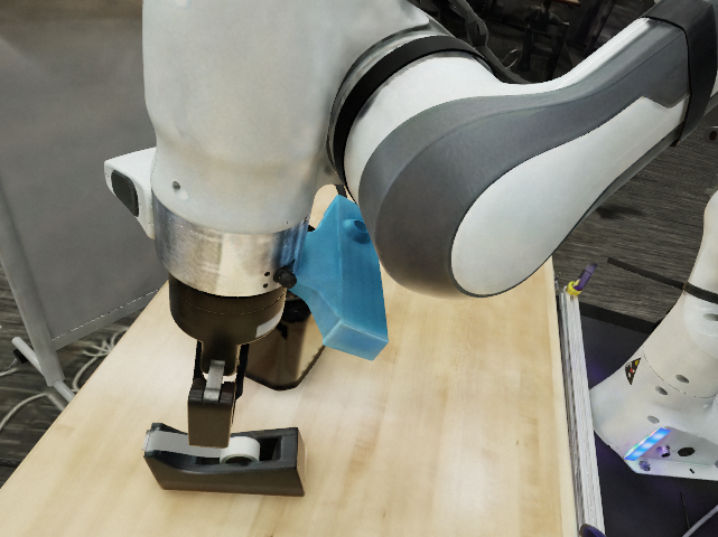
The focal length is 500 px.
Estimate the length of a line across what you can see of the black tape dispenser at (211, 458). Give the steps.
Physical size ≈ 15.6 cm
Opposite edges: (143, 456), (306, 462)
Size in pixels = √((306 - 143)² + (462 - 456)²) = 163 px
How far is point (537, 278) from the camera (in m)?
0.94
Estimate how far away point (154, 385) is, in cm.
58.6
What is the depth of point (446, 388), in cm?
69.6
